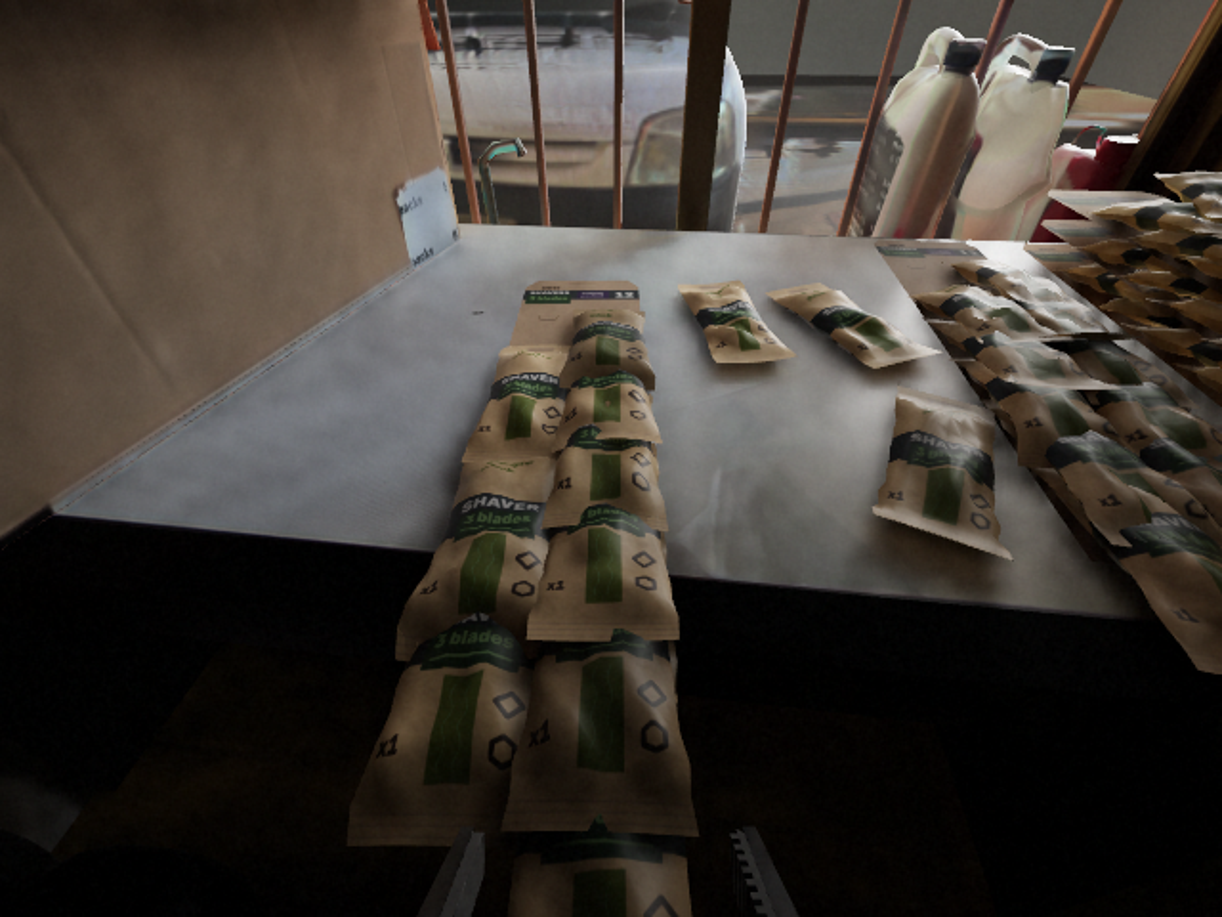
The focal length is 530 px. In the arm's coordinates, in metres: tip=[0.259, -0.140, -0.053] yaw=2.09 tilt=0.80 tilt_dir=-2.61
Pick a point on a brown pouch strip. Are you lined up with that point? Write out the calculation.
Brown pouch strip: at (1062, 400)
Going straight down, the gripper lands at: (609, 879)
Error right in the picture: about 0.286 m
Error up in the picture: about 0.241 m
Picture right, in the arm's axes = (cos(yaw), sin(yaw)) = (cos(2.09), sin(2.09)) = (-0.496, 0.868)
Picture up, in the arm's axes = (-sin(yaw), cos(yaw)) = (-0.868, -0.496)
Move = error right * picture right + error up * picture up = 0.286 * (-0.496, 0.868) + 0.241 * (-0.868, -0.496) = (-0.351, 0.129) m
Goal = tip + move = (0.259, -0.140) + (-0.351, 0.129) = (-0.092, -0.011) m
Length of the move = sqrt((-0.351)^2 + 0.129^2) = 0.374 m
Lined up (within 0.02 m)? 0.374 >= 0.02, so no
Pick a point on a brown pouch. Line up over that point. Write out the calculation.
Brown pouch: at (632, 765)
Going straight down, the gripper lands at: (609, 879)
Error right in the picture: about 0.008 m
Error up in the picture: about 0.031 m
Picture right, in the arm's axes = (cos(yaw), sin(yaw)) = (cos(2.09), sin(2.09)) = (-0.496, 0.868)
Picture up, in the arm's axes = (-sin(yaw), cos(yaw)) = (-0.868, -0.496)
Move = error right * picture right + error up * picture up = 0.008 * (-0.496, 0.868) + 0.031 * (-0.868, -0.496) = (-0.031, -0.008) m
Goal = tip + move = (0.259, -0.140) + (-0.031, -0.008) = (0.228, -0.148) m
Length of the move = sqrt((-0.031)^2 + (-0.008)^2) = 0.032 m
Already lined up (within 0.02 m)? 0.032 >= 0.02, so no
